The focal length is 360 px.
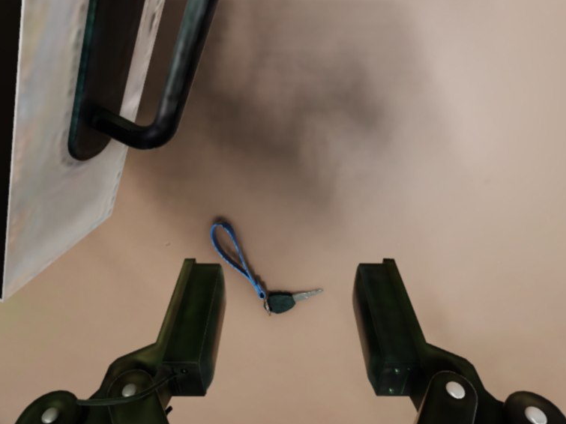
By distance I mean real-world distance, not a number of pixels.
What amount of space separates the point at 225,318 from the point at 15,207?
305 mm

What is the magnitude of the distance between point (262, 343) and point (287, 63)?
30.5cm

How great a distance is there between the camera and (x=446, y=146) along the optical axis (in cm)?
28.3

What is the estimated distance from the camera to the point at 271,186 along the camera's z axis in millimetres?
323

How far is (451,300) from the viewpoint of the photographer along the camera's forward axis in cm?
34.9

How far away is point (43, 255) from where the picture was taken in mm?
166

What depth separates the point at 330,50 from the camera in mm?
265

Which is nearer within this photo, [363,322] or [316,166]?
[363,322]

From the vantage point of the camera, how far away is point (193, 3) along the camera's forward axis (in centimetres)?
12.1

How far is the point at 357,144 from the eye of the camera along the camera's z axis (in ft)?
0.96

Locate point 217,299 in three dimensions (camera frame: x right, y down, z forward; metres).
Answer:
(-0.025, 0.033, 0.133)

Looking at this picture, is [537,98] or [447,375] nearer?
[447,375]

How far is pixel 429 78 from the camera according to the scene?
0.863 feet

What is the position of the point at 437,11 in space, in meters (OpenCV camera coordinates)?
(0.105, -0.136, 0.244)

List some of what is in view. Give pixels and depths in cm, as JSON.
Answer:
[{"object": "key", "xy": [285, 298], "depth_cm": 37.0}]

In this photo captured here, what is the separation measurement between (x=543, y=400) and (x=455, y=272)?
0.835ft

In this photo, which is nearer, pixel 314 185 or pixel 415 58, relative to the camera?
pixel 415 58

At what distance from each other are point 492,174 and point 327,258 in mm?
158
